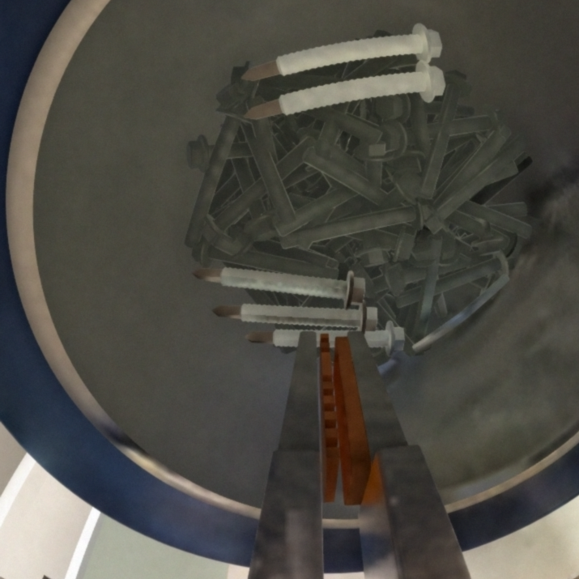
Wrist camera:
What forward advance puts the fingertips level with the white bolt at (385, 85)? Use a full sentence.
The axial distance from the jaws to the white bolt at (385, 85) is 18 mm.
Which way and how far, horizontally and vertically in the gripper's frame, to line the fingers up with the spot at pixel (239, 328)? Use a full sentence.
The alignment correction needed for the spot at pixel (239, 328) in gripper coordinates is 32 mm left and 11 mm down.
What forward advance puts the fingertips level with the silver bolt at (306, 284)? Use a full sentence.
The axial distance from the jaws to the silver bolt at (306, 284) is 21 mm.
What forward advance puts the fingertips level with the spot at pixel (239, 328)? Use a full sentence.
The axial distance from the jaws to the spot at pixel (239, 328) is 33 mm.
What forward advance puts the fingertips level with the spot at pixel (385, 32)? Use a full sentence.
The axial distance from the jaws to the spot at pixel (385, 32) is 27 mm.
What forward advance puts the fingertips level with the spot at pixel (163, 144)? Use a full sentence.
The axial distance from the jaws to the spot at pixel (163, 144) is 17 mm.
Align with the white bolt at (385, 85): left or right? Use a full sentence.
In this image, the white bolt at (385, 85) sits on the gripper's right.
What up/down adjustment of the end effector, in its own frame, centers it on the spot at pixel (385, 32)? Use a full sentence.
In gripper coordinates, the vertical correction needed to align with the spot at pixel (385, 32) is 92 mm up.
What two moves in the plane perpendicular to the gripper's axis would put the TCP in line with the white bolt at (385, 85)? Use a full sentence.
To line the gripper up with the white bolt at (385, 85) in its own frame, it should move 15 mm right and 71 mm up.
